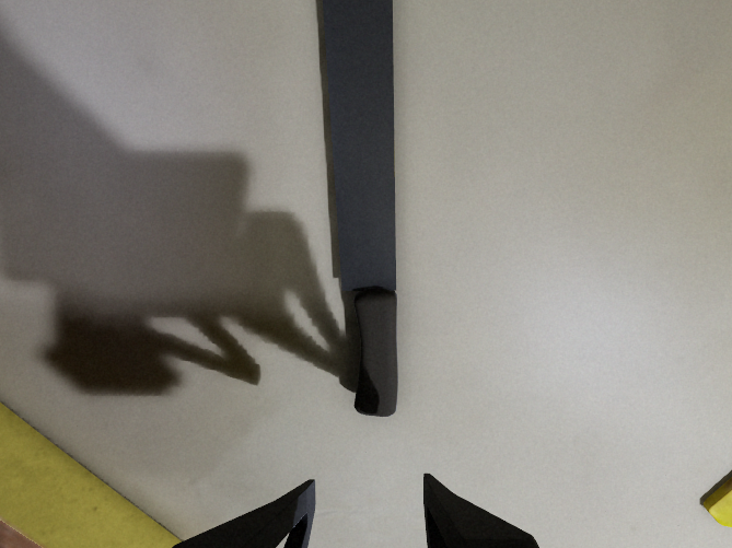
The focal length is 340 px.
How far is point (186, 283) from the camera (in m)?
0.178
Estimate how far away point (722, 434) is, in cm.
20.7
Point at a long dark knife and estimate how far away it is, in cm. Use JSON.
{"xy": [357, 172], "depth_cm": 15.1}
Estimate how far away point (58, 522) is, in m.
0.199
